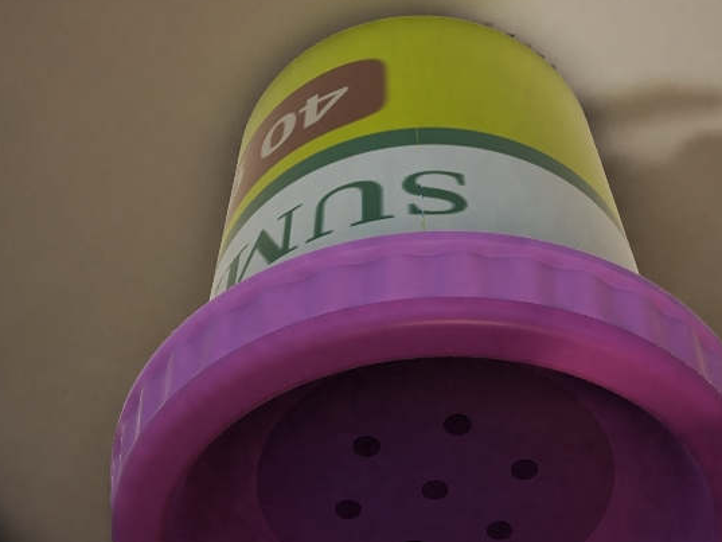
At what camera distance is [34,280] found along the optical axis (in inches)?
5.84

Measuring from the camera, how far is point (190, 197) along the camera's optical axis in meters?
0.14

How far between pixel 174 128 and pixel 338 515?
0.05 meters

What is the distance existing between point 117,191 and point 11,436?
1.70 inches

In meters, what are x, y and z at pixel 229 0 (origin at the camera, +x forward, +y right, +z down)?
(0.126, -0.013, -0.028)

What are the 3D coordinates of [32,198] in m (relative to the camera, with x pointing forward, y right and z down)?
(0.141, -0.037, -0.008)

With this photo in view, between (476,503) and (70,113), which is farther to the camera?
(70,113)

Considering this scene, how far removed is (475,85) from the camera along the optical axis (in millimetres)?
115

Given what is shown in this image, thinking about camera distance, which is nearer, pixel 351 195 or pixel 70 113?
pixel 351 195

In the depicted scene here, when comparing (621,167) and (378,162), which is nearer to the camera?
(378,162)

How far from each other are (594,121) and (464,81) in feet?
0.09

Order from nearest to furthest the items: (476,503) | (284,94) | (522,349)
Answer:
1. (522,349)
2. (476,503)
3. (284,94)

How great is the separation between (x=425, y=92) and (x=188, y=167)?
3.7cm

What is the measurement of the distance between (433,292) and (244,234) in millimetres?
31

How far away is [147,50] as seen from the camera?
130mm

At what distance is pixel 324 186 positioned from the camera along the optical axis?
103mm

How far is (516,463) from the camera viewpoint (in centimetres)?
9.9

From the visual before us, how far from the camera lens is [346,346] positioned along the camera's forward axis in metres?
0.08

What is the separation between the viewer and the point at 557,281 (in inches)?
3.29

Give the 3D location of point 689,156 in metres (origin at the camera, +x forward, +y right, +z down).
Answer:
(0.138, 0.037, -0.013)

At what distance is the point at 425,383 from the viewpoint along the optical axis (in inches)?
3.71

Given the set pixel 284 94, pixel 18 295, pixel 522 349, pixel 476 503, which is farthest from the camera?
pixel 18 295
